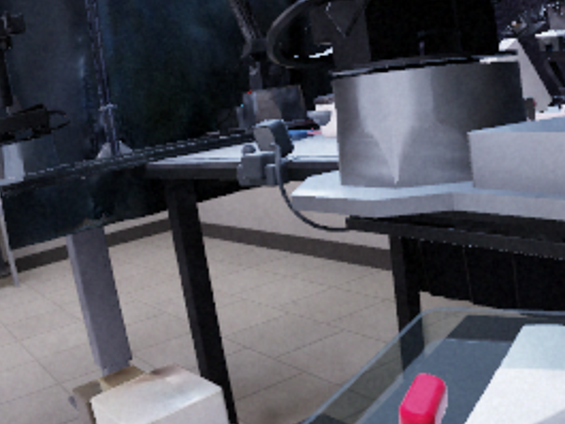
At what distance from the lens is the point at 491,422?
1.400ft

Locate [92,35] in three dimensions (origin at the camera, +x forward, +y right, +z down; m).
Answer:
(1.308, -0.385, -0.364)

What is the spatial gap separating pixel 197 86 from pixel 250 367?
1.032 metres

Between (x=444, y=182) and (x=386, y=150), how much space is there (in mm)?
31

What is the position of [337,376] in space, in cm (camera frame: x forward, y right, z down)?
(198.8, 16.7, 49.5)

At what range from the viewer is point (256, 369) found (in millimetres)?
2133

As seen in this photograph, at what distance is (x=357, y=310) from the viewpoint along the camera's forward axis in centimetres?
257.2

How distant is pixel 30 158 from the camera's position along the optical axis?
109.7 centimetres

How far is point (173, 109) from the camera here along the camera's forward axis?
1457mm

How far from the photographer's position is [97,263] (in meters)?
1.528

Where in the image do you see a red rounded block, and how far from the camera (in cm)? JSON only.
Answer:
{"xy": [421, 408], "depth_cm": 44.9}

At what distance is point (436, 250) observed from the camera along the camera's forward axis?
5.737ft

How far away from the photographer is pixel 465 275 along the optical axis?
1.693 metres
